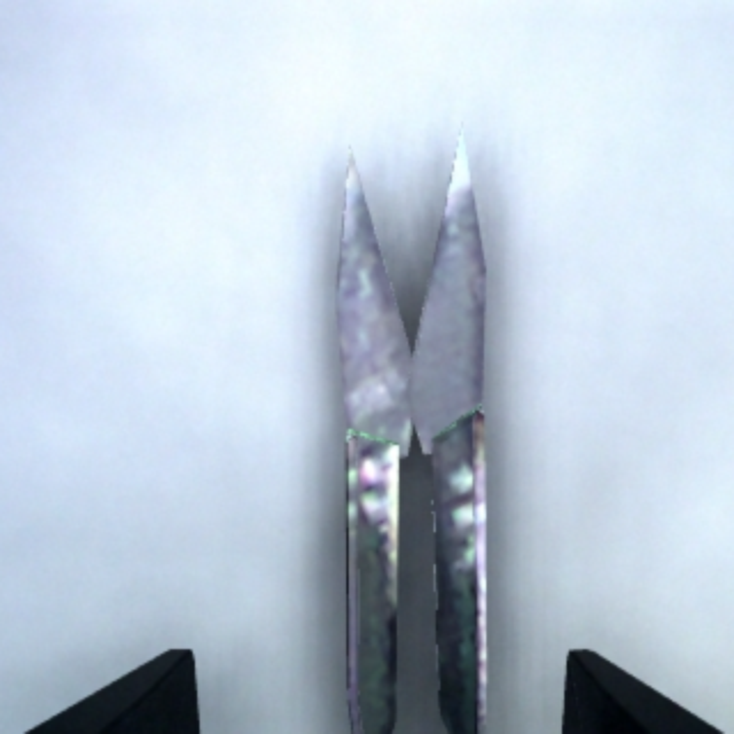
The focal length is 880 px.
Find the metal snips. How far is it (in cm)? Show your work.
Pixel: (379, 441)
Endpoints: (346, 428), (483, 428)
Apparent size = 483 - 346 = 137 px
Real size ≈ 1.9 cm
Depth = focal length * real size / apparent size = 880 * 1.9 / 137 = 12.2 cm
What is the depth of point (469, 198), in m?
0.12
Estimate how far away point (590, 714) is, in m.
0.09
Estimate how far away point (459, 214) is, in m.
0.12
